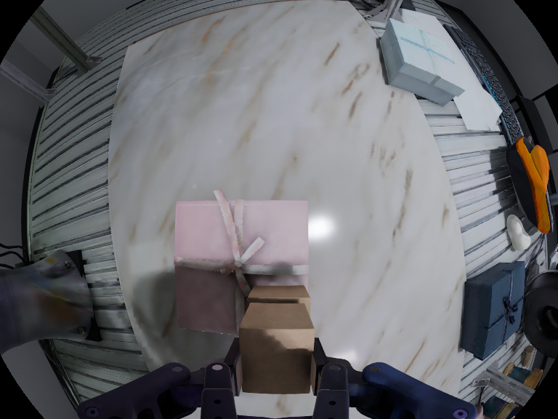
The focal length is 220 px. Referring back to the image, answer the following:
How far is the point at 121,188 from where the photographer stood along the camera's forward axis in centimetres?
30.4

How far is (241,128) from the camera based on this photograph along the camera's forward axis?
1.032 ft

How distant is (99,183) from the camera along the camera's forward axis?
1.021 feet

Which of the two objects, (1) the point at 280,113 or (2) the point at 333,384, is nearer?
(2) the point at 333,384

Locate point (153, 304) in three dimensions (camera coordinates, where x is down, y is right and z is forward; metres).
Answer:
(0.150, -0.198, 0.280)

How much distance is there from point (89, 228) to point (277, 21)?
579 millimetres

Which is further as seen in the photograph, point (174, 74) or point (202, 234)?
point (174, 74)

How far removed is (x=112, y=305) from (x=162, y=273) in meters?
0.142

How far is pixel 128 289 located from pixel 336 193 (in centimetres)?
36.5

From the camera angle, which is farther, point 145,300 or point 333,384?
point 145,300

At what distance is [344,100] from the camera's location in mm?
321

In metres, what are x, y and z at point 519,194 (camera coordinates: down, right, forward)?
(-0.031, 0.502, 0.247)

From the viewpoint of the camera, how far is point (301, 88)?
0.324m

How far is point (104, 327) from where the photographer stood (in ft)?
0.941

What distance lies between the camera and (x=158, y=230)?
29.5cm

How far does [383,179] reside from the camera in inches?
11.94

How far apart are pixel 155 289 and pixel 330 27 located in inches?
24.08
